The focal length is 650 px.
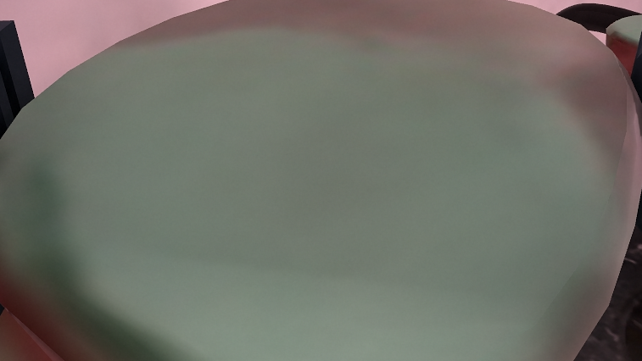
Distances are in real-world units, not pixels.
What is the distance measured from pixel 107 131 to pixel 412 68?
0.106 feet

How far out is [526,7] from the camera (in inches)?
3.24

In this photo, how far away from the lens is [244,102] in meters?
0.066

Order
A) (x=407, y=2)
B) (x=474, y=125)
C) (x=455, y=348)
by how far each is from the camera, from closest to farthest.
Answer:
(x=455, y=348)
(x=474, y=125)
(x=407, y=2)

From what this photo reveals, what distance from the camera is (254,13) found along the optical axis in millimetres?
84

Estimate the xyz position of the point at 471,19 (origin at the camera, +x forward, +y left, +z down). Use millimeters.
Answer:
(80, -19, -20)

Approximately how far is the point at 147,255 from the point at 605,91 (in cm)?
4.7

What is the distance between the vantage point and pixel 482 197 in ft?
0.171

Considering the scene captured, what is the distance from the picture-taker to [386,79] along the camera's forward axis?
6.8cm

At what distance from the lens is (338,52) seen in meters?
0.074

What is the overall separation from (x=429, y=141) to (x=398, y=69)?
0.046ft

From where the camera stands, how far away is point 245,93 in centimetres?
6.7

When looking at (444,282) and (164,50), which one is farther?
(164,50)

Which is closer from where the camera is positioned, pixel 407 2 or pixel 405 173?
pixel 405 173

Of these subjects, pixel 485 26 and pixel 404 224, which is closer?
pixel 404 224

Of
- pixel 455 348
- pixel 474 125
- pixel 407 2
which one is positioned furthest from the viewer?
pixel 407 2

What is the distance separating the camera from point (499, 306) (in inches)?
1.69

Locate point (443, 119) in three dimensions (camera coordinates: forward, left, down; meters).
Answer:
(0.062, -0.012, -0.006)

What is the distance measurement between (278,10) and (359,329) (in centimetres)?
5.4

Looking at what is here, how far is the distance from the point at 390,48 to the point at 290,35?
1.3 centimetres

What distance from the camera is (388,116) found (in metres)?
0.062

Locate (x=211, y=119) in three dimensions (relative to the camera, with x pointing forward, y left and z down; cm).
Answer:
(6.3, 1.1, -0.6)

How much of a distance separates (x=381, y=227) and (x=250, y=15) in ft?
0.144
